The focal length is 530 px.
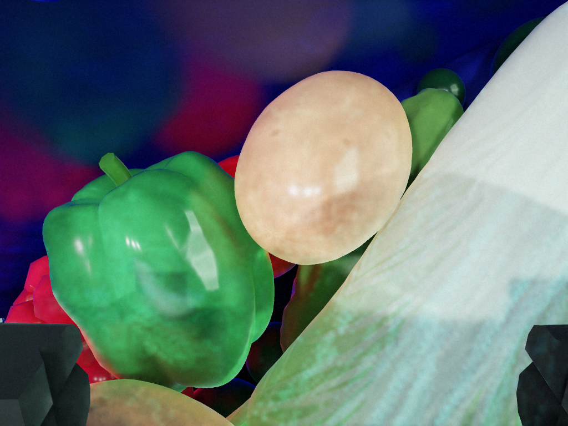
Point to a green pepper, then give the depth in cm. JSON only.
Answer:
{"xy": [145, 288], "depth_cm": 15.5}

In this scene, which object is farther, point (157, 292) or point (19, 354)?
point (157, 292)

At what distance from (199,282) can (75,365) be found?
8.3 centimetres

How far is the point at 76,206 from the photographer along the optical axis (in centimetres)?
16.6

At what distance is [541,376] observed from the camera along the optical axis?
74 mm

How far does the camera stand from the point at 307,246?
6.14 inches

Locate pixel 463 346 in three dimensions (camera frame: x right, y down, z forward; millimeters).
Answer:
(51, 38, 149)

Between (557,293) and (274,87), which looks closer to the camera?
(557,293)

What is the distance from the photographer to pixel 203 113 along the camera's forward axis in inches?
7.45

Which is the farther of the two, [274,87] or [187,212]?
[274,87]

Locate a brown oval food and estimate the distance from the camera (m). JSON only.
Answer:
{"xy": [341, 179], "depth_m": 0.151}

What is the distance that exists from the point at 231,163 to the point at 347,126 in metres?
0.08

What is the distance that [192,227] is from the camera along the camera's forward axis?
160mm

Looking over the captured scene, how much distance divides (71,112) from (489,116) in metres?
0.13

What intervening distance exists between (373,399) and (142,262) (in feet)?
0.26

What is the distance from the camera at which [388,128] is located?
0.17 metres

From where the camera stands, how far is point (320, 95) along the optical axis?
0.17m

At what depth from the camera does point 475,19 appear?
210mm

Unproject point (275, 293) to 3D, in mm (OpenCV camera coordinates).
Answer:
(-4, 42, 271)
